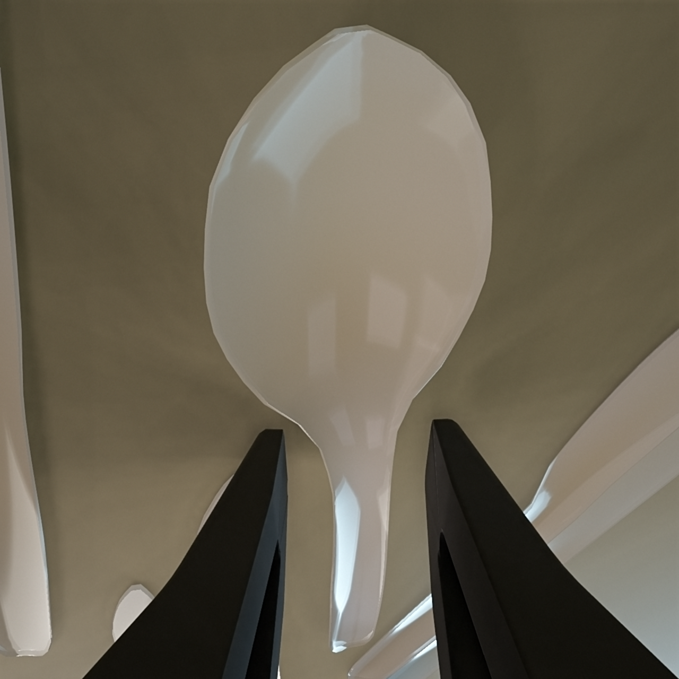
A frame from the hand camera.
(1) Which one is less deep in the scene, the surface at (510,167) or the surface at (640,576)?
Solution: surface at (510,167)
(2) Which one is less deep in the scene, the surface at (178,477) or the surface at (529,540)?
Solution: surface at (529,540)
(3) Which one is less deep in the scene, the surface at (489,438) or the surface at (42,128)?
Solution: surface at (42,128)
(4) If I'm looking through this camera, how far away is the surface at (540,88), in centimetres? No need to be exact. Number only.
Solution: 7
